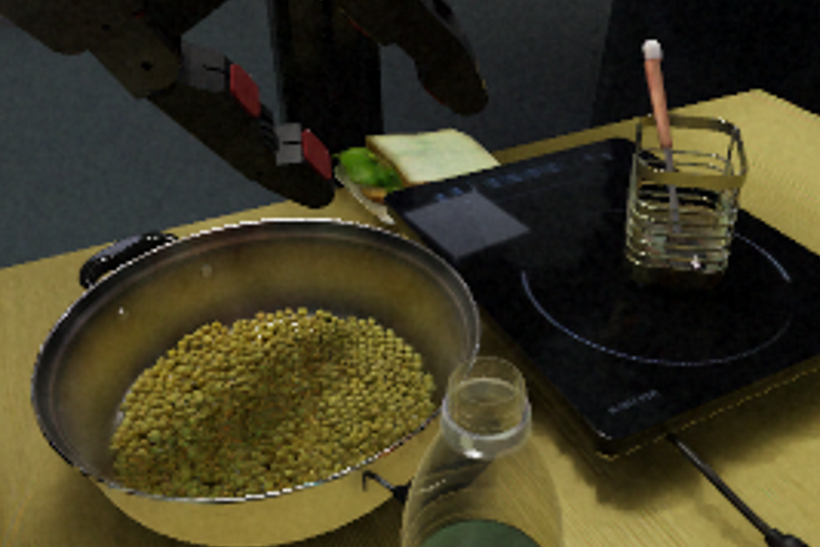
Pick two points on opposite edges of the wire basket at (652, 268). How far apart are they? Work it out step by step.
Real size ≈ 7.7 cm
Opposite edges: (630, 195), (740, 207)
Apparent size = √((740 - 630)² + (207 - 195)²) = 111 px
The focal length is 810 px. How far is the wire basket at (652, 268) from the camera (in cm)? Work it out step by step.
Distance = focal length · real size / apparent size = 810 · 7.7 / 111 = 56.2 cm
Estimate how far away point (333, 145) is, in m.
1.19
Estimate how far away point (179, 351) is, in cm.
60.4
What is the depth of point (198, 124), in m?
0.49
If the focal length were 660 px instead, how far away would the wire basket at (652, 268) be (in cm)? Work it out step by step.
Distance = focal length · real size / apparent size = 660 · 7.7 / 111 = 45.8 cm
